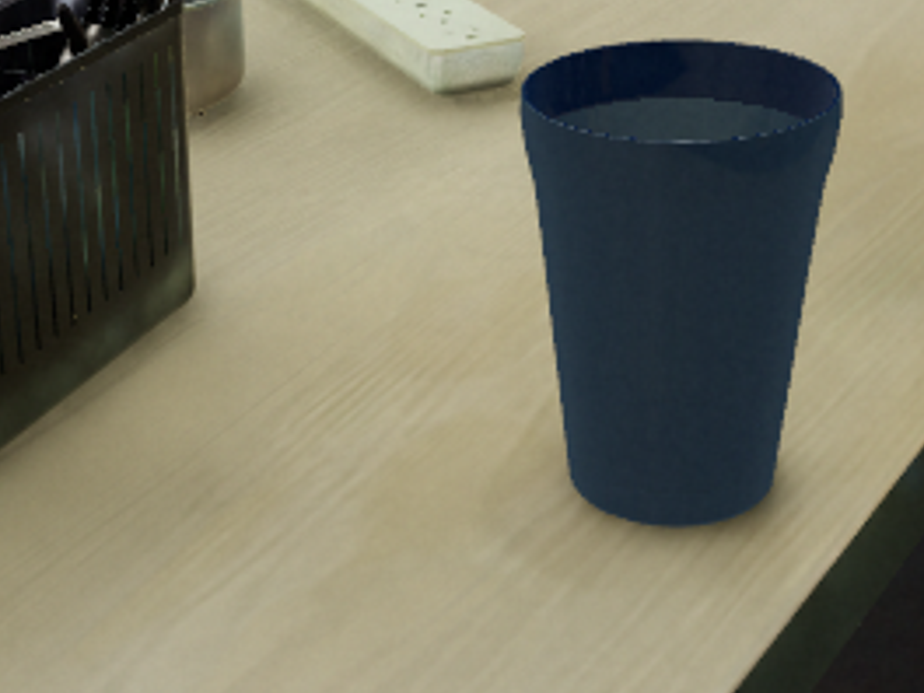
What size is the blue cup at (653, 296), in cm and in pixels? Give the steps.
True size ≈ 13.8 cm
Edge pixels: (622, 517), (691, 38)
Size in the image = √((691 - 622)² + (517 - 38)²) = 484 px
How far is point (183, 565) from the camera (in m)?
0.553
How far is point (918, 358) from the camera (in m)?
0.644
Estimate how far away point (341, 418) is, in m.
0.626
